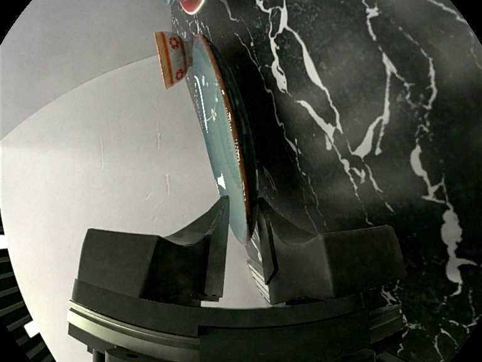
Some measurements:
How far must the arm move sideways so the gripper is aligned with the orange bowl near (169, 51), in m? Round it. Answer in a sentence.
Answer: Compared with the fingertips, the orange bowl sits off to the side by 0.11 m left.
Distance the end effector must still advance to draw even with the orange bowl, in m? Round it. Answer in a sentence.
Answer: In the pointing direction, the distance still to close between the jaws and the orange bowl is 0.22 m.
